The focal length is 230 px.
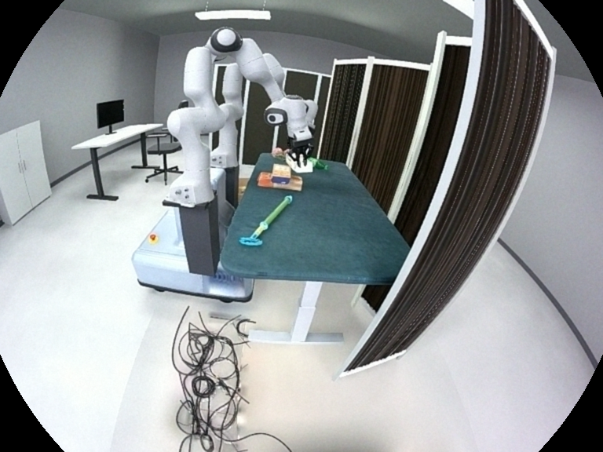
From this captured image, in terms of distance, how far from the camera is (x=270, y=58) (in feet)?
3.20

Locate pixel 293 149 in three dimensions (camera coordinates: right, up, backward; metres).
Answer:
(-0.037, 0.345, -0.979)

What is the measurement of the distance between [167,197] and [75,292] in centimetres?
124.2

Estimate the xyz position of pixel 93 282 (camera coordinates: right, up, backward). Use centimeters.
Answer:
(-156.5, -42.1, -114.4)

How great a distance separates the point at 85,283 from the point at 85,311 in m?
0.28

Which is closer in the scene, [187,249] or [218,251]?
[187,249]

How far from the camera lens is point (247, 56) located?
676 mm

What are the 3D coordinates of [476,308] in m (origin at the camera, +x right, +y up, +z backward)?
(1.605, -0.761, -1.540)

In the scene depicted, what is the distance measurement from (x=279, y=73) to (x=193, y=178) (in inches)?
28.98

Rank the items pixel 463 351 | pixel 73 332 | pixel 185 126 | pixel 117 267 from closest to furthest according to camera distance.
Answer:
1. pixel 185 126
2. pixel 73 332
3. pixel 463 351
4. pixel 117 267

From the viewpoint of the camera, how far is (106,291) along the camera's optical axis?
1.13 m

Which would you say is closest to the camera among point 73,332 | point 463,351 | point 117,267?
point 73,332

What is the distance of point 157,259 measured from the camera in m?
1.08

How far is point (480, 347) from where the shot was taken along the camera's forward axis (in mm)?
1179

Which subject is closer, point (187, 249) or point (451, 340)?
point (187, 249)

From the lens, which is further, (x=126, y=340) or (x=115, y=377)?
(x=126, y=340)

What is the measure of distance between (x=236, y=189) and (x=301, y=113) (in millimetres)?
770

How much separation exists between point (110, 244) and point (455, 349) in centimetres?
293.7

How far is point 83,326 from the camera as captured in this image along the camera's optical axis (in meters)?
0.84

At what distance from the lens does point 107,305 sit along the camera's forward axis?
41.10 inches

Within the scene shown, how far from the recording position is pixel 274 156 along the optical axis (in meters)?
1.63

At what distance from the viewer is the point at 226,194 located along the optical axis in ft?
4.50

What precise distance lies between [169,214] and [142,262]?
51.4 centimetres
